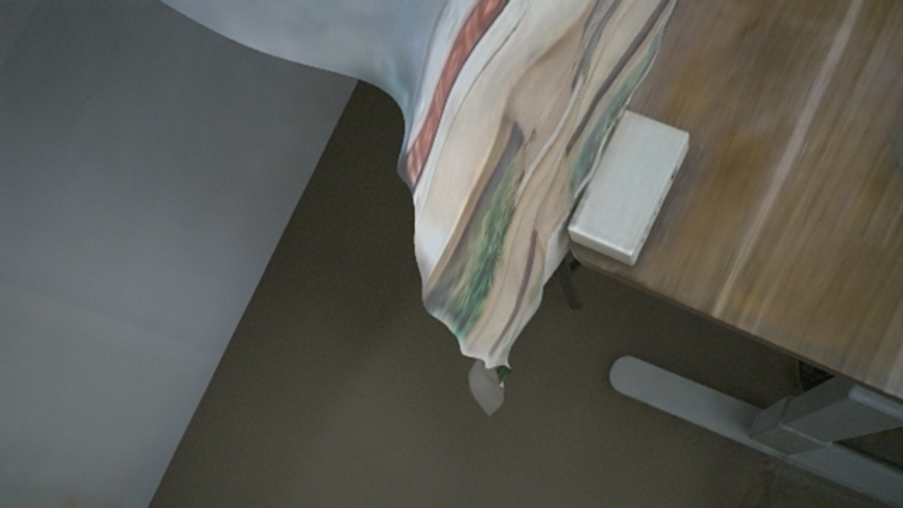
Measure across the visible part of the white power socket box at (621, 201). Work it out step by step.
True span ≈ 14.4 cm
Edge pixels: (598, 251), (659, 121)
Span in pixels = √((659 - 598)² + (251 - 121)²) = 144 px
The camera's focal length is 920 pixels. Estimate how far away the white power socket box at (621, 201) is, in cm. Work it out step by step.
Distance = focal length × true span / span in pixels = 920 × 14.4 / 144 = 92.0 cm
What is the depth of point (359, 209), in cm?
195.7
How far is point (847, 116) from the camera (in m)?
0.936
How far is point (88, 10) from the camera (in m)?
1.255
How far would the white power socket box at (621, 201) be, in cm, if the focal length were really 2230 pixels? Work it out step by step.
Distance = focal length × true span / span in pixels = 2230 × 14.4 / 144 = 223.0 cm
